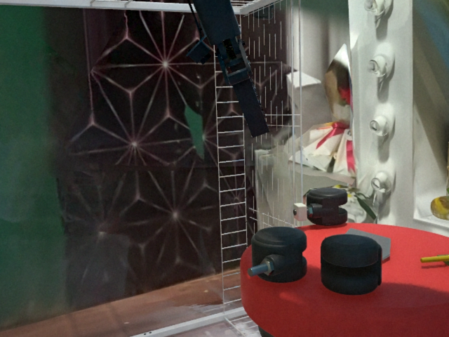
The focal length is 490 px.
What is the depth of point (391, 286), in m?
0.433
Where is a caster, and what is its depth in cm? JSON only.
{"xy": [289, 265], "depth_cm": 43.5}
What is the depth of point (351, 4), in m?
1.547
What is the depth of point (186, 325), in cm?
127.0
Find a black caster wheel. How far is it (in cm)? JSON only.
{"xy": [329, 209], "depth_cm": 60.7}
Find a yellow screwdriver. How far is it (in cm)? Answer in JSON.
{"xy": [427, 260], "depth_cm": 47.2}
